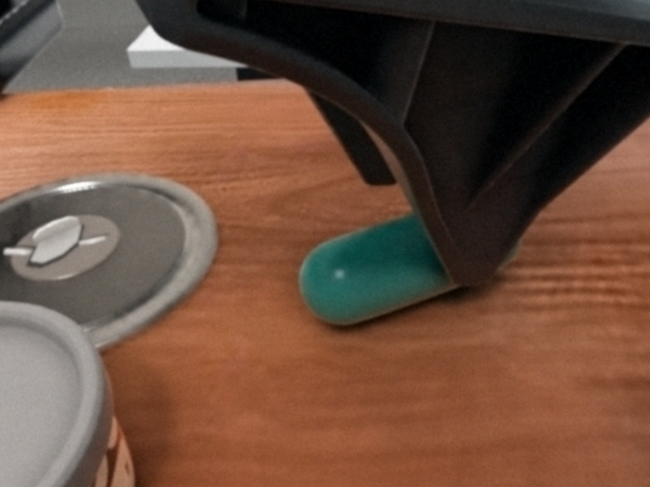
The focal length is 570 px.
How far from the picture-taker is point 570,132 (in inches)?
5.10

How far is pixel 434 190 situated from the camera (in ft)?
0.409

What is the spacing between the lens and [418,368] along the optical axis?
0.506 ft

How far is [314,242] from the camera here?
7.83 inches

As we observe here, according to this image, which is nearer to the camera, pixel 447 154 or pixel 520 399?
pixel 447 154

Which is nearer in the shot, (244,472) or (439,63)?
(439,63)

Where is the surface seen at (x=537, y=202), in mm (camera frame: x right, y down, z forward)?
(52, -10, 140)

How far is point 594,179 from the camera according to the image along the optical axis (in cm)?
22.5

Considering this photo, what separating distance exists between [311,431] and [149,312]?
63mm

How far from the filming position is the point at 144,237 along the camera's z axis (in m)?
0.200

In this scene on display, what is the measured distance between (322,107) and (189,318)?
0.075 meters

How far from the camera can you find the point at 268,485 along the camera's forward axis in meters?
0.129

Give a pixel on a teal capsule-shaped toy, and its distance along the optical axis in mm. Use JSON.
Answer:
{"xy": [393, 265], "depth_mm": 155}

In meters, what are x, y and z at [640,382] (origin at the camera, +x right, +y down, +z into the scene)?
(0.082, 0.036, 0.149)

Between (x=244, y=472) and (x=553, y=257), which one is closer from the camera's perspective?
(x=244, y=472)

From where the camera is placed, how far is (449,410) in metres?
0.144

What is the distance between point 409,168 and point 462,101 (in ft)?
0.062
